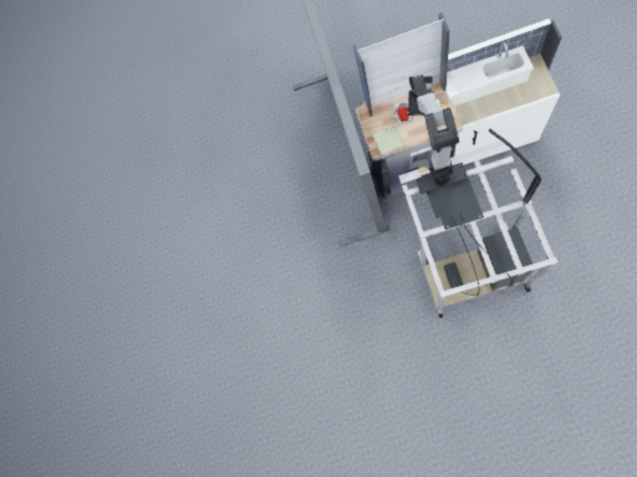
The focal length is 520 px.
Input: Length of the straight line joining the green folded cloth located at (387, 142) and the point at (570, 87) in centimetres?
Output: 124cm
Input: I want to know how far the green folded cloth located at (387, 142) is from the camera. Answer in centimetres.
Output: 223cm
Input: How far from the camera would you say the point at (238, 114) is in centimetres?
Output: 314cm
